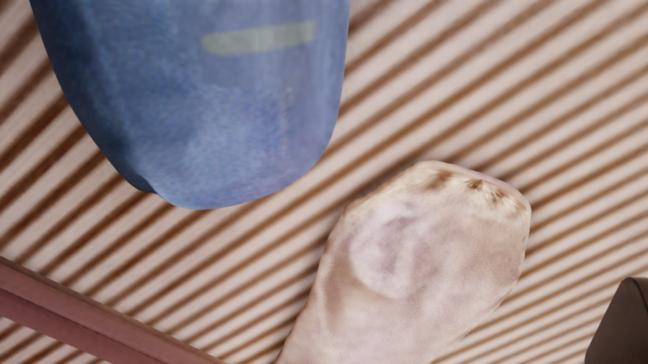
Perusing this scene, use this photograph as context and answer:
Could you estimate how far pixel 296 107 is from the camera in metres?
0.124

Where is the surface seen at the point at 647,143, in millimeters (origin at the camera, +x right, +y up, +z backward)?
(86, 10, -184)

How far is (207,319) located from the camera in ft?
0.795

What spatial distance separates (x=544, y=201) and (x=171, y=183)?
116mm

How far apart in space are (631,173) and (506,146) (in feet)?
0.126

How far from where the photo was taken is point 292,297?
233 mm

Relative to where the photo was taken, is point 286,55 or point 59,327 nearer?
point 286,55

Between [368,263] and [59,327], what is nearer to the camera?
[368,263]

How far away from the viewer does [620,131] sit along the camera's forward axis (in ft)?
0.593

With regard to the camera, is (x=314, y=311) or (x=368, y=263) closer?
(x=368, y=263)

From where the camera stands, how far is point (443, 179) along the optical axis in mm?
181

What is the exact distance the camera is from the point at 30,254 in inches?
8.46

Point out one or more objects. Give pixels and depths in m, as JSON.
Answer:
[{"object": "pale pink loose sock", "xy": [467, 225], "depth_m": 0.189}]

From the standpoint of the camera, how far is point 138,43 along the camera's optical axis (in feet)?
0.354

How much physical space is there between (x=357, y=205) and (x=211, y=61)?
8.7 cm

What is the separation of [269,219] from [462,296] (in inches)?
2.55

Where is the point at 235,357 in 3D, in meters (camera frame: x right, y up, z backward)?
(-0.033, -0.066, -0.261)

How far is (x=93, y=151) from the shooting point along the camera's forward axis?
0.184 metres
